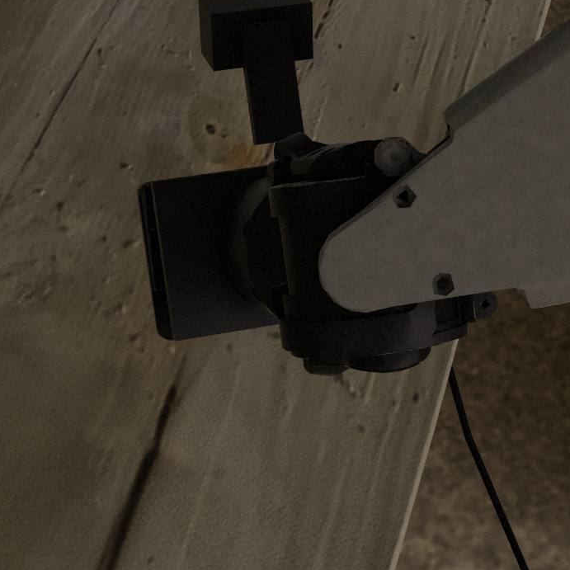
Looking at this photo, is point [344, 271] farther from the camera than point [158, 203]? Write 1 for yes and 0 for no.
0
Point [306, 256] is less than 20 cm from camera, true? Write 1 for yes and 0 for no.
0
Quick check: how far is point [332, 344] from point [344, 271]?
About 3.0 cm
